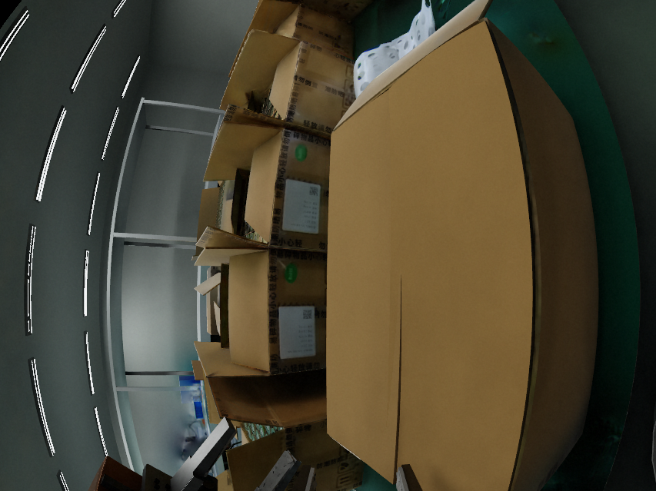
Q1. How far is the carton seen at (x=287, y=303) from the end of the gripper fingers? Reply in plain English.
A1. roughly 327 millimeters

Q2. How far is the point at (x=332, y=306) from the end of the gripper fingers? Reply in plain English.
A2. roughly 148 millimeters

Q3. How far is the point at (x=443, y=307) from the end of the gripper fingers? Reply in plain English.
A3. roughly 106 millimeters

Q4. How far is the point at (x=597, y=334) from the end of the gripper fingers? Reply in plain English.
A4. roughly 224 millimeters

